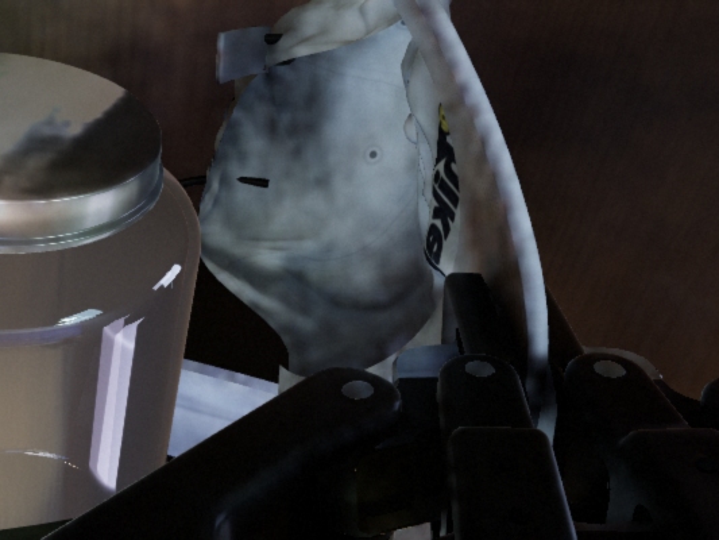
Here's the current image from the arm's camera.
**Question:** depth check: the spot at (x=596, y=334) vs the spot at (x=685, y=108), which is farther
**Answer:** the spot at (x=596, y=334)

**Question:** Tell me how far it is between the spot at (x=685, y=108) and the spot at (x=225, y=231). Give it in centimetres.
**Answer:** 18.6 centimeters

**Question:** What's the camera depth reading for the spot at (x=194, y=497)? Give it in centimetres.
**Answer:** 9.6 centimeters

